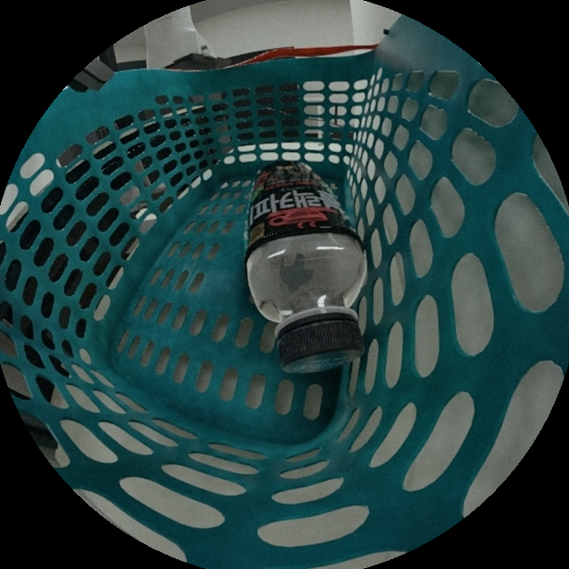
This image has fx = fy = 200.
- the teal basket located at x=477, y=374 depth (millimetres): 23
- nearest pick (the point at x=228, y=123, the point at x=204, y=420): point at x=204, y=420
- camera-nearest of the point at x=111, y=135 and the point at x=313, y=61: point at x=111, y=135
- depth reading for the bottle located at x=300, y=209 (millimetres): 101
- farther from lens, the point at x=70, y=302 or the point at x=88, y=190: point at x=88, y=190
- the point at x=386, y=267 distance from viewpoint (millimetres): 84
